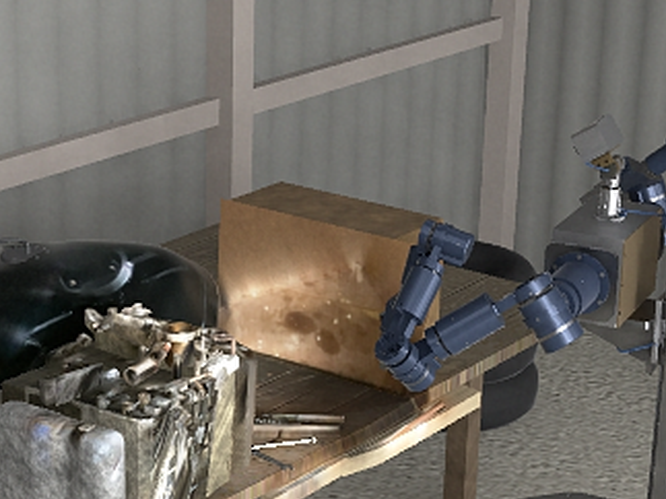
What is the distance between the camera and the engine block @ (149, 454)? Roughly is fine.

3.7 m

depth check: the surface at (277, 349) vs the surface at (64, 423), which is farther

the surface at (277, 349)

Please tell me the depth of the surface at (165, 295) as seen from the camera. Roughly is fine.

4.5 m

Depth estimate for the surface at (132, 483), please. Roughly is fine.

3.7 m

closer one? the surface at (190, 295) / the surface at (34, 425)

the surface at (34, 425)

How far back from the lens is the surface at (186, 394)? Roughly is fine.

3.8 m

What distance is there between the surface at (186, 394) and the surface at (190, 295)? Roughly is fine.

0.8 m

